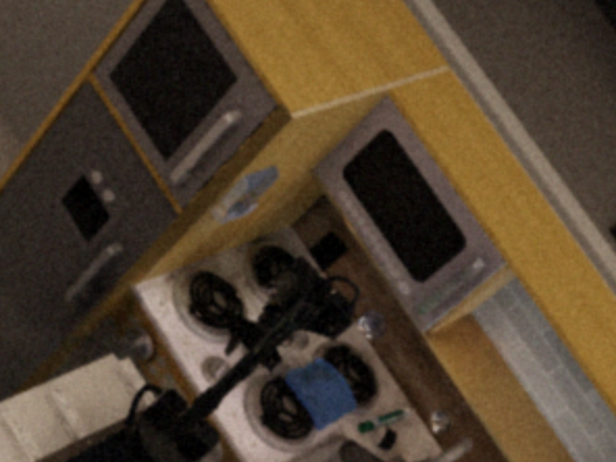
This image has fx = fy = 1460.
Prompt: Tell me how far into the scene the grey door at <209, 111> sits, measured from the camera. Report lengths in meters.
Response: Looks like 2.07 meters.

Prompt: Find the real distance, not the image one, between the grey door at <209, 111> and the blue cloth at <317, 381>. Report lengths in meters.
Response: Straight line: 0.52 meters.

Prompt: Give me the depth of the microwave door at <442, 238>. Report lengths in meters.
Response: It's about 2.16 meters away.

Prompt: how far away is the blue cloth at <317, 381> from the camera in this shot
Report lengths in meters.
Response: About 2.35 meters from the camera.

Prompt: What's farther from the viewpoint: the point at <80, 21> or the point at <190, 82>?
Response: The point at <80, 21>.

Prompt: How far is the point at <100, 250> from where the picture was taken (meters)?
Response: Around 2.29 meters.

